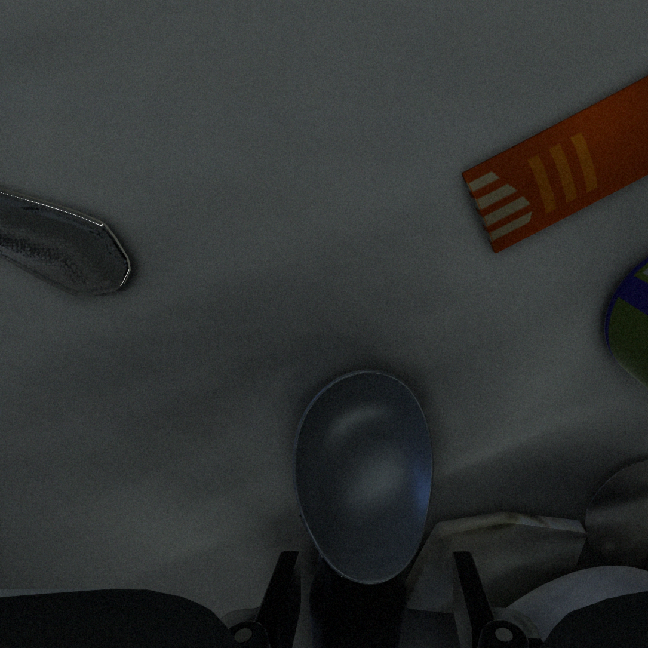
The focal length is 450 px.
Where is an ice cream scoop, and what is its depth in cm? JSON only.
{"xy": [386, 436], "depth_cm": 15.4}
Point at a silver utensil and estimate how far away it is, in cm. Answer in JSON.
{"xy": [88, 248], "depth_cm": 12.0}
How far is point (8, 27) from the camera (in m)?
0.103
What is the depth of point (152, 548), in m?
0.162
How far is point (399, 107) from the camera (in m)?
0.123
